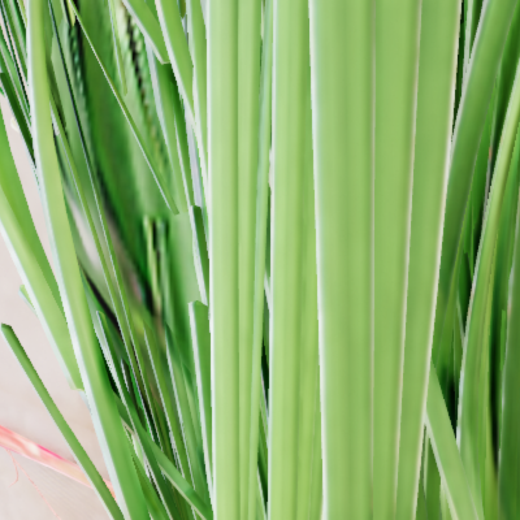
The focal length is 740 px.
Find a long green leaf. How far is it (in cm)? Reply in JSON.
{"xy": [402, 142], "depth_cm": 7.0}
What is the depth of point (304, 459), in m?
0.13
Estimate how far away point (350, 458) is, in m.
0.08
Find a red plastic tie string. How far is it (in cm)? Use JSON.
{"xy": [5, 441], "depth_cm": 27.1}
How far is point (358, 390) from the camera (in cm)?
7.9
